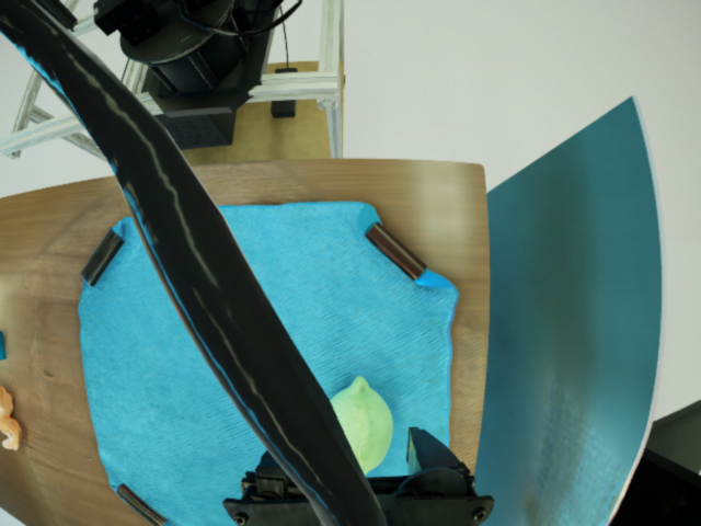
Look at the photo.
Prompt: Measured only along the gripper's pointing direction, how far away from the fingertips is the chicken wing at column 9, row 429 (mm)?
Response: Moving straight along its axis, the tool tip reaches the level of the chicken wing at column 9, row 429 after 31 mm.

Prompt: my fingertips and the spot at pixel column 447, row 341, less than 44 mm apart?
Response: No

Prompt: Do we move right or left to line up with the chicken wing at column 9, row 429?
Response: From the hand's current position, the chicken wing at column 9, row 429 is to the left.

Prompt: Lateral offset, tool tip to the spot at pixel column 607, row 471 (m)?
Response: The lateral offset of the spot at pixel column 607, row 471 from the gripper fingertips is 0.201 m to the right.

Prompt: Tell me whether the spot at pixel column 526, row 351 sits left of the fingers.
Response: No

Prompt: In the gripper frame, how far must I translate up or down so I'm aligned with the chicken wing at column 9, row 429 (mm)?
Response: The TCP, moving up or down in the tool frame to center on the chicken wing at column 9, row 429, needs to go 73 mm down.

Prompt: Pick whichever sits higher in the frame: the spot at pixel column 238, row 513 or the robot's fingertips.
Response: In the frame, the robot's fingertips appear higher than the spot at pixel column 238, row 513.

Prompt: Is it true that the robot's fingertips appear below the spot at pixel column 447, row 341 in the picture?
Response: Yes.

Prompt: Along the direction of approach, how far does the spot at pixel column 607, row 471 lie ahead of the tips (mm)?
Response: Ignoring sideways offset, the spot at pixel column 607, row 471 is ahead of the fingertips along the gripper's pointing direction by 18 mm.

